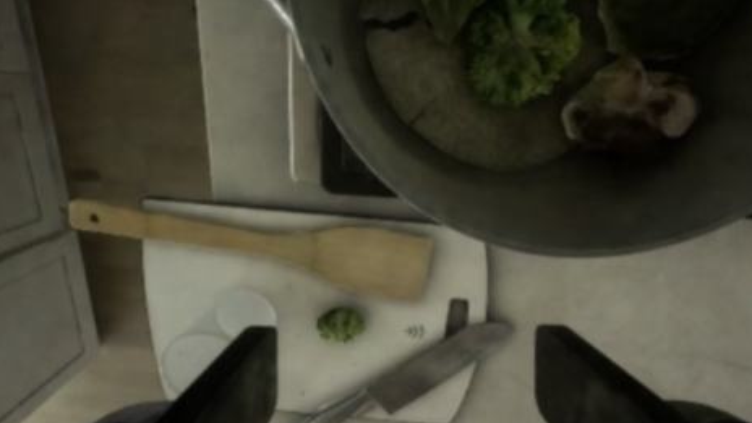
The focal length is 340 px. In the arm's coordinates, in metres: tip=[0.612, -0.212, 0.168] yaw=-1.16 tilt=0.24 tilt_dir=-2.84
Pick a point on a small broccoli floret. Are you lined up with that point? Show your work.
Small broccoli floret: at (347, 321)
Spot straight below the gripper: (397, 195)
Offset right in the image: about -0.041 m
Offset up in the image: about -0.120 m
Image right, in the arm's axes = (cos(yaw), sin(yaw)) = (cos(-1.16), sin(-1.16)) = (0.399, -0.917)
Image up, in the arm's axes = (-sin(yaw), cos(yaw)) = (0.917, 0.399)
Move = offset right * image right + offset up * image up = -0.041 * (0.399, -0.917) + (-0.120) * (0.917, 0.399) = (-0.126, -0.010) m
New position = tip + move = (0.612, -0.212) + (-0.126, -0.010) = (0.486, -0.222) m
Distance to move = sqrt((-0.126)^2 + (-0.010)^2) = 0.126 m
Lined up (within 0.02 m)? 0.126 >= 0.02, so no
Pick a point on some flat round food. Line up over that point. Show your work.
Flat round food: at (474, 125)
Spot straight below the gripper: (397, 195)
Offset right in the image: about 0.045 m
Offset up in the image: about 0.049 m
Image right, in the arm's axes = (cos(yaw), sin(yaw)) = (cos(-1.16), sin(-1.16)) = (0.399, -0.917)
Image up, in the arm's axes = (-sin(yaw), cos(yaw)) = (0.917, 0.399)
Move = offset right * image right + offset up * image up = 0.045 * (0.399, -0.917) + 0.049 * (0.917, 0.399) = (0.063, -0.022) m
New position = tip + move = (0.612, -0.212) + (0.063, -0.022) = (0.675, -0.234) m
Distance to move = sqrt(0.063^2 + (-0.022)^2) = 0.067 m
Lined up already (within 0.02 m)? 0.067 >= 0.02, so no
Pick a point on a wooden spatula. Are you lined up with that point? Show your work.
Wooden spatula: at (394, 273)
Spot straight below the gripper: (397, 195)
Offset right in the image: about -0.001 m
Offset up in the image: about -0.077 m
Image right, in the arm's axes = (cos(yaw), sin(yaw)) = (cos(-1.16), sin(-1.16)) = (0.399, -0.917)
Image up, in the arm's axes = (-sin(yaw), cos(yaw)) = (0.917, 0.399)
Move = offset right * image right + offset up * image up = -0.001 * (0.399, -0.917) + (-0.077) * (0.917, 0.399) = (-0.071, -0.030) m
New position = tip + move = (0.612, -0.212) + (-0.071, -0.030) = (0.541, -0.242) m
Distance to move = sqrt((-0.071)^2 + (-0.030)^2) = 0.077 m
Lined up (within 0.02 m)? 0.077 >= 0.02, so no
